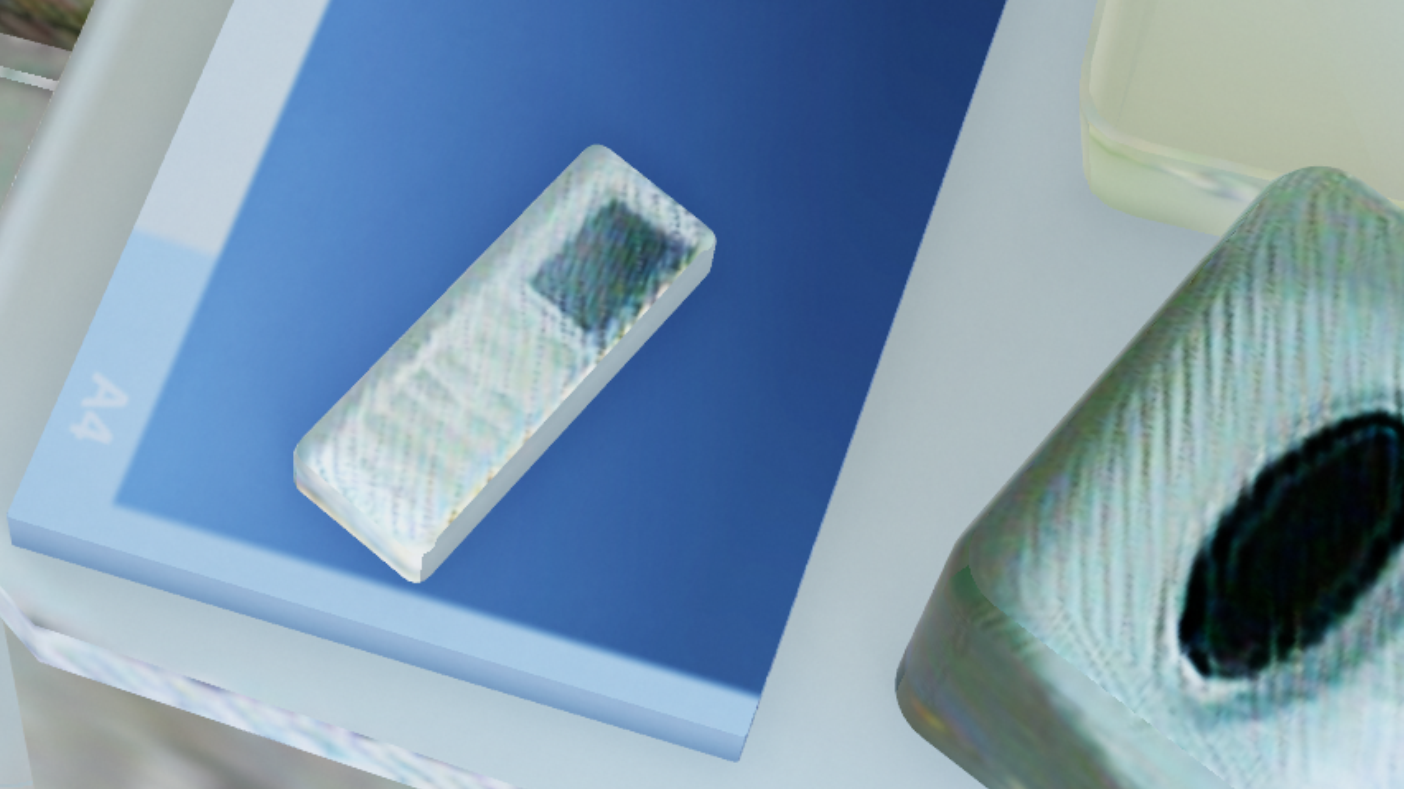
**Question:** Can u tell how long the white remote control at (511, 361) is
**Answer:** 12.0 cm

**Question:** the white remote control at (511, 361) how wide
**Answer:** 4.5 cm

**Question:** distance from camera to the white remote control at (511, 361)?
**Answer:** 95.9 cm

